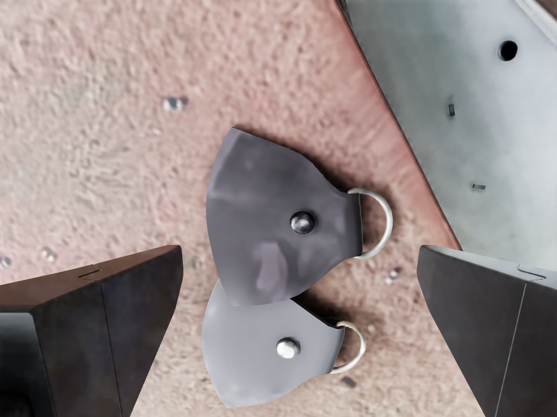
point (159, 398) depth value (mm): 204
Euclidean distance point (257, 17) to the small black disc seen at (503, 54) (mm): 119
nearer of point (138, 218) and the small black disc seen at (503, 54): point (138, 218)
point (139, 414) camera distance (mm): 208
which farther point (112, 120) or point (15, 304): point (112, 120)
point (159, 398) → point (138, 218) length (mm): 82
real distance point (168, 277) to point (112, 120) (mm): 59
